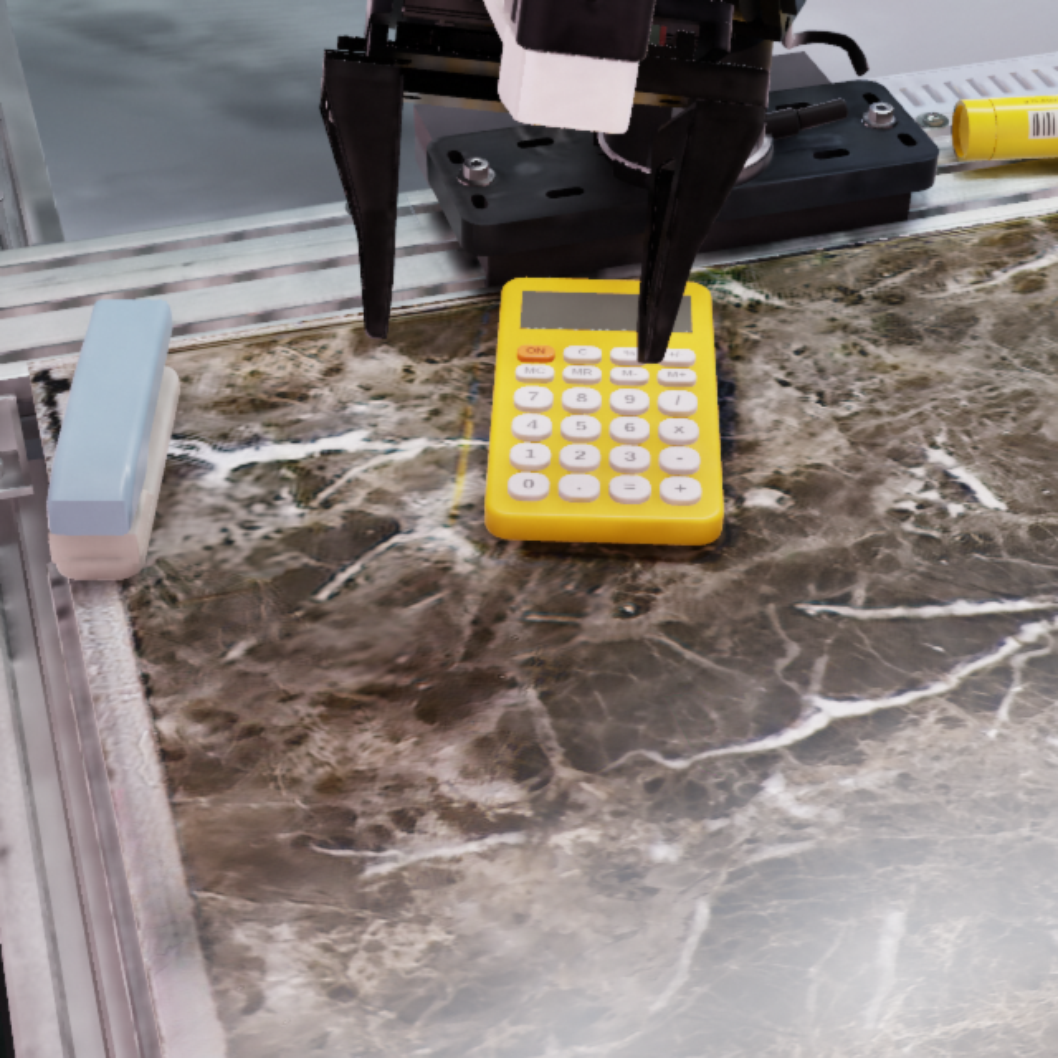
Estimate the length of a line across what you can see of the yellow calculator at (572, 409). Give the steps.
Actual span ≈ 7.9 cm
Opposite edges: (492, 407), (717, 414)
Apparent span = √((717 − 492)² + (414 − 407)²) = 225 px
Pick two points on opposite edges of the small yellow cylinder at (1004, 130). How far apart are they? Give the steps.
Actual span ≈ 2.6 cm
Opposite edges: (1003, 97), (1006, 159)
Apparent span = √((1006 − 1003)² + (159 − 97)²) = 62 px
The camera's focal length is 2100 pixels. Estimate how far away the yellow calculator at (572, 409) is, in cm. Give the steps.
Distance from the camera = focal length × actual span ÷ apparent span = 2100 × 7.9 ÷ 225 = 73.7 cm
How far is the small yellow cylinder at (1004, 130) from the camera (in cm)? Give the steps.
Distance from the camera = focal length × actual span ÷ apparent span = 2100 × 2.6 ÷ 62 = 88.1 cm
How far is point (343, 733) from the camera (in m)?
0.634
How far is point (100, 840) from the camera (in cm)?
62.0
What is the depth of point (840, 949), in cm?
57.2
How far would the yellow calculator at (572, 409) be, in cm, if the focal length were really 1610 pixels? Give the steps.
Distance from the camera = focal length × actual span ÷ apparent span = 1610 × 7.9 ÷ 225 = 56.5 cm
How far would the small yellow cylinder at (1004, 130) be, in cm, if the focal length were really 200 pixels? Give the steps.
Distance from the camera = focal length × actual span ÷ apparent span = 200 × 2.6 ÷ 62 = 8.4 cm
